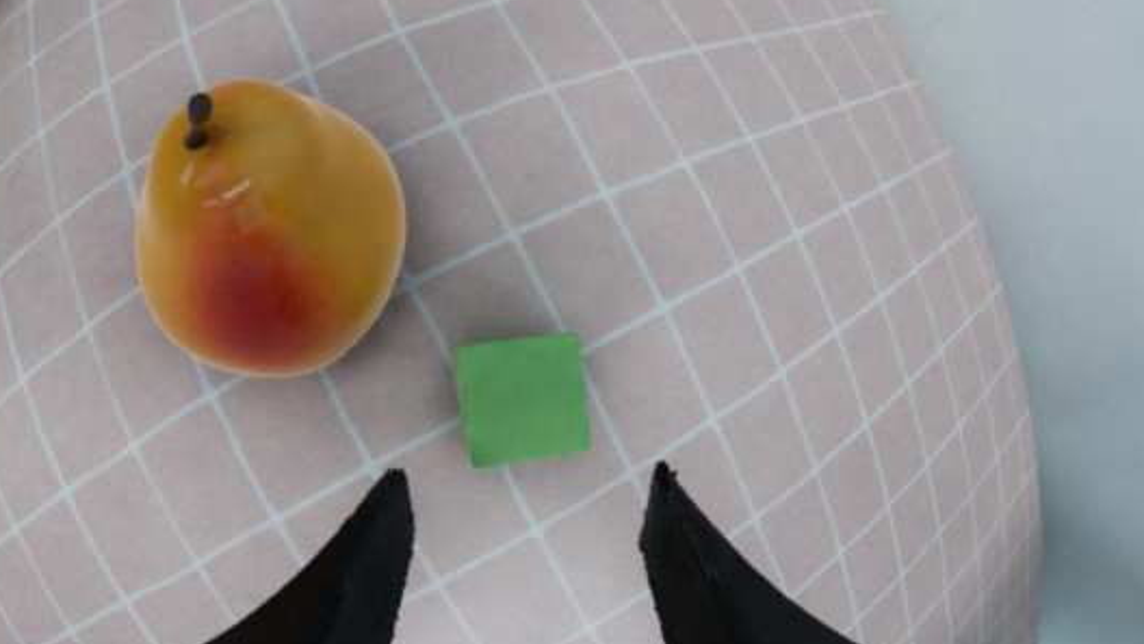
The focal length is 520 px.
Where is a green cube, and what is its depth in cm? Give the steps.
Location: (542, 387)
Edge pixels: (457, 408), (584, 392)
Size in pixels = √((584 - 457)² + (408 - 392)²) = 128 px
Physical size ≈ 3.7 cm
Distance from the camera = focal length × physical size / size in pixels = 520 × 3.7 / 128 = 15.0 cm
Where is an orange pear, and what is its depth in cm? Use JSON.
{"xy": [284, 183], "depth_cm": 8.7}
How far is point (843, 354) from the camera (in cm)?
20.4
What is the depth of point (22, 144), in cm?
12.9
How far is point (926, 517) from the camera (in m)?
0.22
